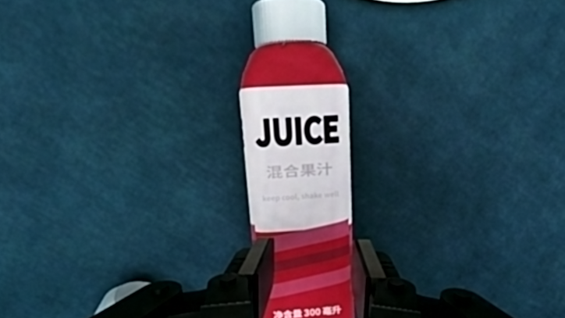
(1) Distance between end-effector fingertips and the spot at (496, 233) in cm? Digits only.
Solution: 18.0
